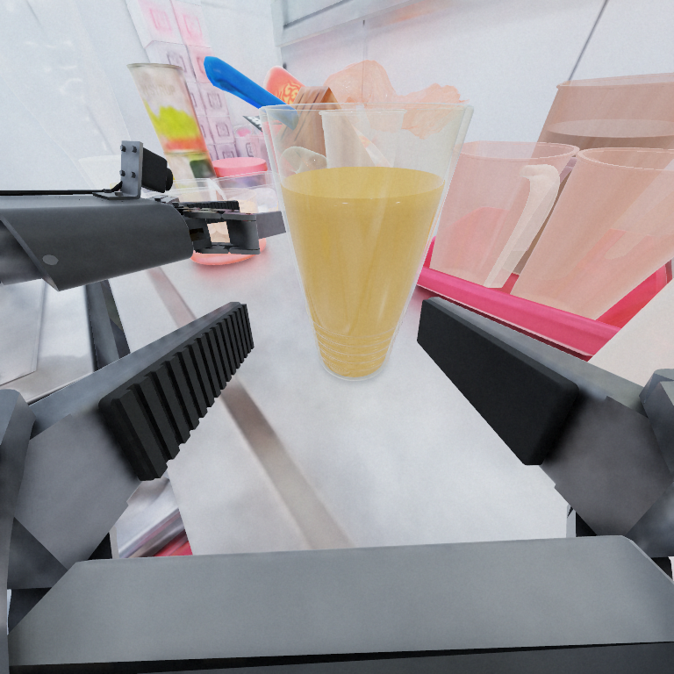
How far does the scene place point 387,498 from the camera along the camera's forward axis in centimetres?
12.7

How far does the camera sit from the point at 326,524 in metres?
0.12

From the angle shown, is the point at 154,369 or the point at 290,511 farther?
the point at 290,511

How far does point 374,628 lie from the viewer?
0.047ft

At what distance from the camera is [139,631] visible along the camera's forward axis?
1.4 centimetres

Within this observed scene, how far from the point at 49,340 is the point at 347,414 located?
0.33m

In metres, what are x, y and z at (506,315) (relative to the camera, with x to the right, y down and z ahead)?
(0.170, -0.022, 0.221)

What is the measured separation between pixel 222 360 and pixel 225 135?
76.8cm

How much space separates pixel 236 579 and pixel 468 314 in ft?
0.26

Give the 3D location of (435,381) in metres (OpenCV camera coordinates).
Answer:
(0.081, 0.036, 0.182)

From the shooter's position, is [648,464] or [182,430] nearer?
[648,464]

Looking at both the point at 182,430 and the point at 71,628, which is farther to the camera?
the point at 182,430

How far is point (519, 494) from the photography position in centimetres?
12.6

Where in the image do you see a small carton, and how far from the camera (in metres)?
(189, 22), 0.444 metres

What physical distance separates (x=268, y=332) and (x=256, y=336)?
0.50 inches

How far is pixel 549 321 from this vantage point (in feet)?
0.64

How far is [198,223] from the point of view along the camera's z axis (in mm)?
175

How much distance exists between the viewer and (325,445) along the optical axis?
0.15 meters
